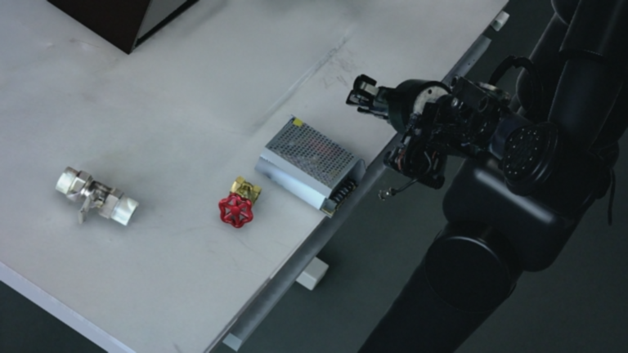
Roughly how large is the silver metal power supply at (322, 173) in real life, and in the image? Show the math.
Real size ≈ 13.2 cm
Endpoints: (270, 140), (352, 192)
Size in pixels = √((352 - 270)² + (192 - 140)²) = 97 px
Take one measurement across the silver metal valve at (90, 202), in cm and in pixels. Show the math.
Real size ≈ 9.9 cm
Endpoints: (56, 184), (129, 222)
Size in pixels = √((129 - 56)² + (222 - 184)²) = 82 px
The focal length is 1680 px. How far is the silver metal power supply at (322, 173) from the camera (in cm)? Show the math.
Distance from the camera = focal length · real size / size in pixels = 1680 · 13.2 / 97 = 228.6 cm
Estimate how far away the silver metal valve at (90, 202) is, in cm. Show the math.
Distance from the camera = focal length · real size / size in pixels = 1680 · 9.9 / 82 = 202.8 cm
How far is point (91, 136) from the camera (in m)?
2.155
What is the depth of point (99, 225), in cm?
203.9
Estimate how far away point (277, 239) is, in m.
2.145
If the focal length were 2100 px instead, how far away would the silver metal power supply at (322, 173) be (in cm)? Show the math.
Distance from the camera = focal length · real size / size in pixels = 2100 · 13.2 / 97 = 285.8 cm
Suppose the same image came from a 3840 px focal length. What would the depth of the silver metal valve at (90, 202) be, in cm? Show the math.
Distance from the camera = focal length · real size / size in pixels = 3840 · 9.9 / 82 = 463.6 cm
